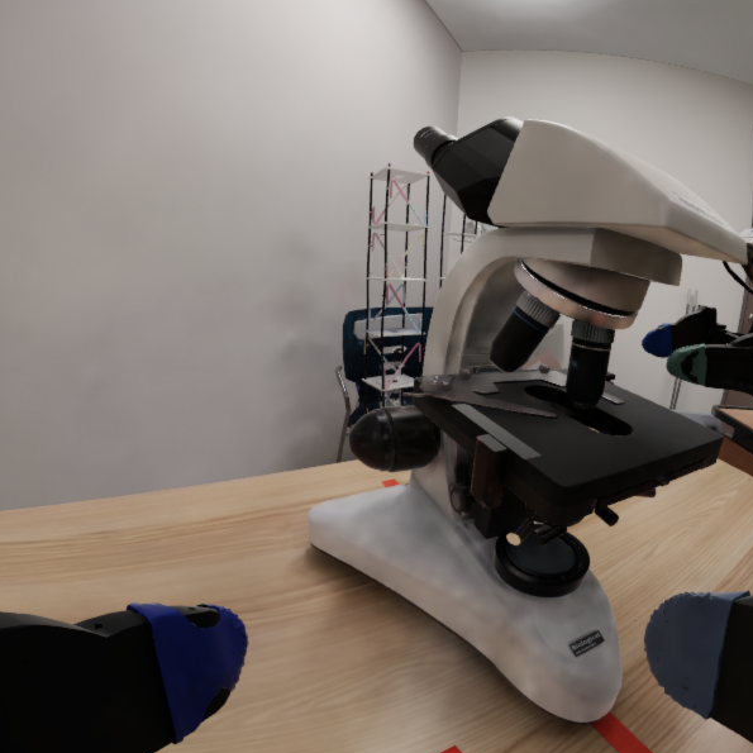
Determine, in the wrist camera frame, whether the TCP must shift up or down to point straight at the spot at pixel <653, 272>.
up
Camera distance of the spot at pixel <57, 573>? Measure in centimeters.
26.5 cm
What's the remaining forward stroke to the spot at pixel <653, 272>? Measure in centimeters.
7.8 cm
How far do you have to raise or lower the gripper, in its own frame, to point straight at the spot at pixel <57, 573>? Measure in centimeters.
down 9.8 cm
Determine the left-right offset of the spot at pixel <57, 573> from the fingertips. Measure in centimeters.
left 36.2 cm
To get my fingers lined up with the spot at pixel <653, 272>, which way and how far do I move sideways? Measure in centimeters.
right 10.4 cm
